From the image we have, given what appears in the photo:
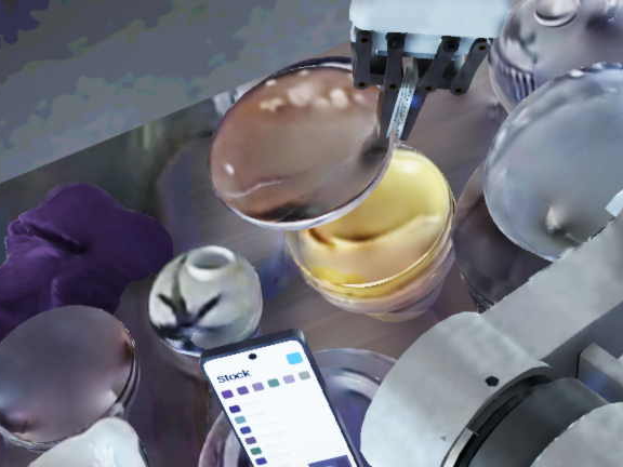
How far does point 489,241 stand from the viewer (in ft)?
5.200

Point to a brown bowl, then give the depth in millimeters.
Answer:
(291, 154), 1402 millimeters

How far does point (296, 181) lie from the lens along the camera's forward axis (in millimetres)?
1387

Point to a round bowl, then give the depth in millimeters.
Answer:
(42,396), 1676 millimeters

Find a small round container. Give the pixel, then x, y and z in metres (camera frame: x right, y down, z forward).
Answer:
(221,290), at (-0.074, 0.047, 1.669)

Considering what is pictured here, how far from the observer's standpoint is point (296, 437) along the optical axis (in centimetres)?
142.3

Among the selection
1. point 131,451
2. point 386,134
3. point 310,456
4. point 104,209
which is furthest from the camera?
point 104,209

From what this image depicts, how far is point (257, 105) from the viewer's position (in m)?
1.416

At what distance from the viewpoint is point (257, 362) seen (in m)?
1.375

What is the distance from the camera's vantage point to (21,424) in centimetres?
165.4

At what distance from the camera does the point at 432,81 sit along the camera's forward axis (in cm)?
129.8

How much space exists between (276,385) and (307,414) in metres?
0.036

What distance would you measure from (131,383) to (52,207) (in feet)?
0.786

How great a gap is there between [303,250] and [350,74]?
0.897 feet

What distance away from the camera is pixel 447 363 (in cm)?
76.7

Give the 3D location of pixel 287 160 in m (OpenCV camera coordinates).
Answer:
(-0.017, -0.050, 1.400)

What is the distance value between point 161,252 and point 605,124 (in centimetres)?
41.5

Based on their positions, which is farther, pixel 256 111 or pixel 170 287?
pixel 170 287

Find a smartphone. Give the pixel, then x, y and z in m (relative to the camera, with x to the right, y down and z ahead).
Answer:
[293,389], at (-0.012, 0.107, 1.393)

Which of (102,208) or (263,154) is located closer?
(263,154)

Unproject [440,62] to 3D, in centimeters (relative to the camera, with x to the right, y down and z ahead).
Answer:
(8.2, -10.8, 128.2)
